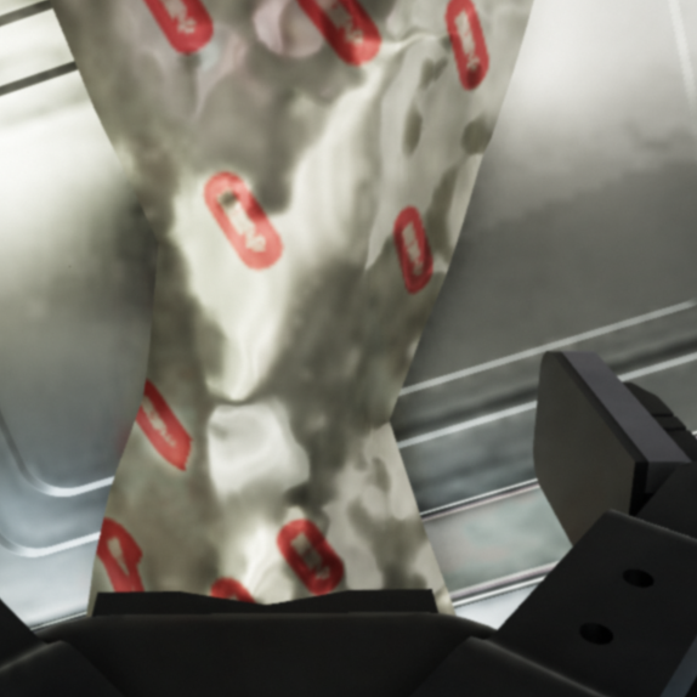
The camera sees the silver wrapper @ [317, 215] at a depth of 0.149 m.
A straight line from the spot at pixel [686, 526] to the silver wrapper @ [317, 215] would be 0.072 m long.
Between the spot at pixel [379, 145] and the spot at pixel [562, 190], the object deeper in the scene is the spot at pixel [562, 190].
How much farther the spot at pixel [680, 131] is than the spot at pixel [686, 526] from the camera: 0.083 m.
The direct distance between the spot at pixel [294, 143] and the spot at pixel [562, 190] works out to 0.064 m.
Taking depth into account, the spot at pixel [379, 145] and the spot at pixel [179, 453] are 0.063 m apart.
